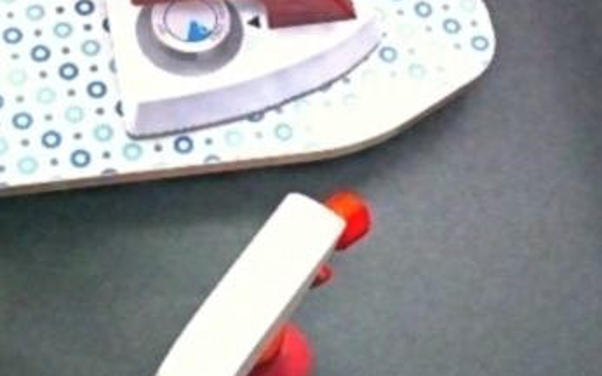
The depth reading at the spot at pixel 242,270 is 45 centimetres.
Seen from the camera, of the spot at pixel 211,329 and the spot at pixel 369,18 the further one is the spot at pixel 369,18.
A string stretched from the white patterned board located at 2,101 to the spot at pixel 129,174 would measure 7 centimetres.
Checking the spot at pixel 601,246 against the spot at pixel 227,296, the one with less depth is the spot at pixel 227,296.
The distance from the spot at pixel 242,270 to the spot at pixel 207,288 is 15 centimetres.
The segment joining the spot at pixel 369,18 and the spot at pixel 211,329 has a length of 21 centimetres.
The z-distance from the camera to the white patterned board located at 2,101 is 58 centimetres.
